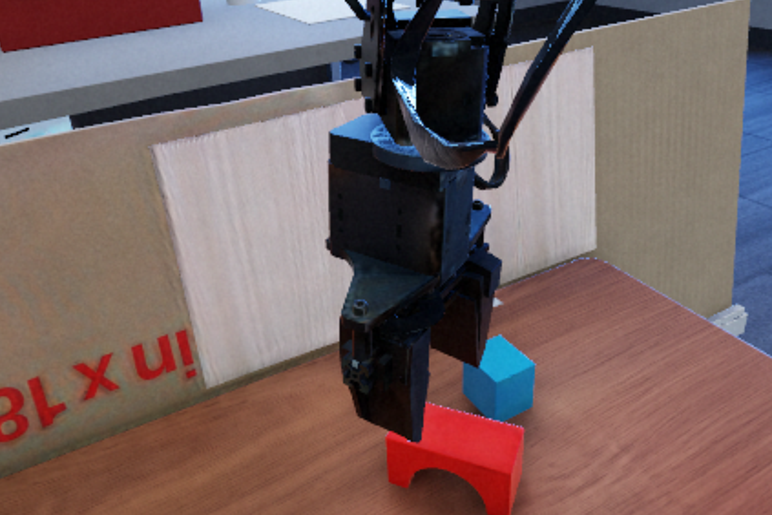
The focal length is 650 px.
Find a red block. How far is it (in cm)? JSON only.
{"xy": [486, 455], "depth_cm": 28.8}
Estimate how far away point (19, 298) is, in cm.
32.3
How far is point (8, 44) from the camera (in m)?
1.129
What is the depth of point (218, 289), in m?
0.367
